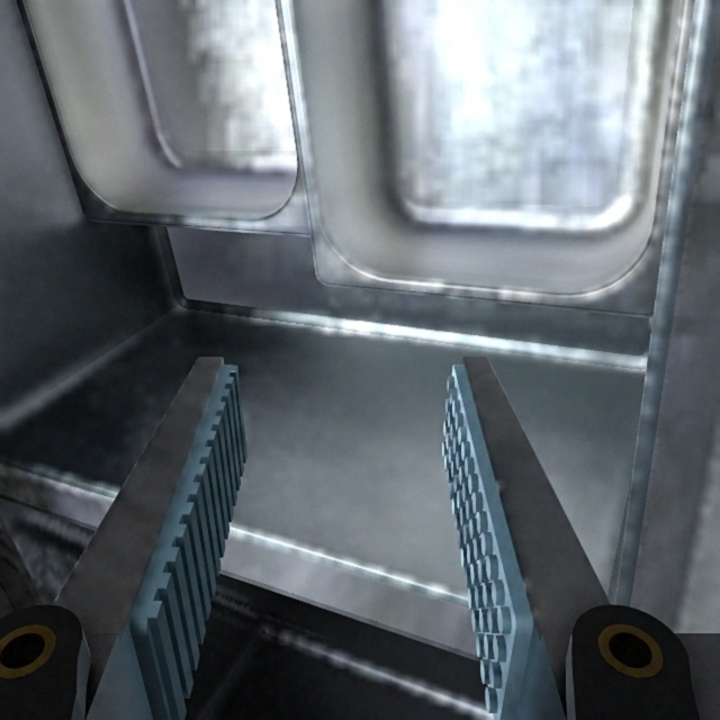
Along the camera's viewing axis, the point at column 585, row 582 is 3.1 inches out.
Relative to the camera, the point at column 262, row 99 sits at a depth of 23.2 inches.
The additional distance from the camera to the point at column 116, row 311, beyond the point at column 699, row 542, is 15.7 inches.
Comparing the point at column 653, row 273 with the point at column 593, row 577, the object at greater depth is the point at column 653, row 273.
